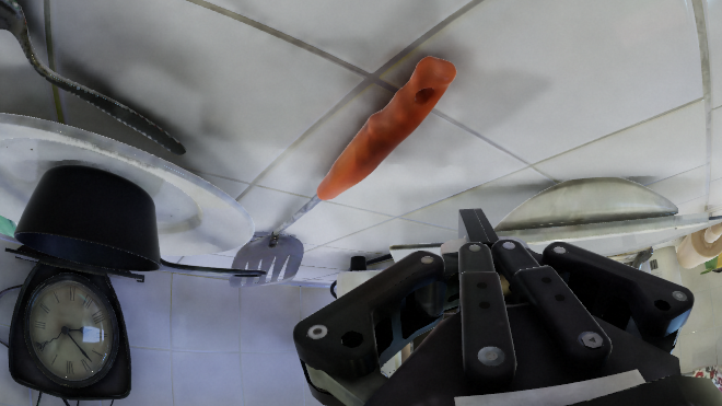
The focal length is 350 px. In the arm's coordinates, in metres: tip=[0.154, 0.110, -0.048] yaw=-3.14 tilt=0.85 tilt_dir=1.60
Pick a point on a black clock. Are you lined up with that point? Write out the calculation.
Black clock: at (78, 303)
Spot straight below the gripper: (463, 166)
Error right in the image ≈ -0.427 m
Error up in the image ≈ -0.126 m
Image right, in the arm's axes = (cos(yaw), sin(yaw)) = (cos(-3.14), sin(-3.14)) = (-1.000, -0.002)
Image up, in the arm's axes = (-sin(yaw), cos(yaw)) = (0.002, -1.000)
Move = error right × image right + error up × image up = -0.427 × (-1.000, -0.002) + (-0.126) × (0.002, -1.000) = (0.427, 0.127) m
Target = tip + move = (0.154, 0.110) + (0.427, 0.127) = (0.581, 0.237) m
Length of the move = √(0.427² + 0.127²) = 0.445 m
Lined up (within 0.02 m)? 0.445 ≥ 0.02, so no
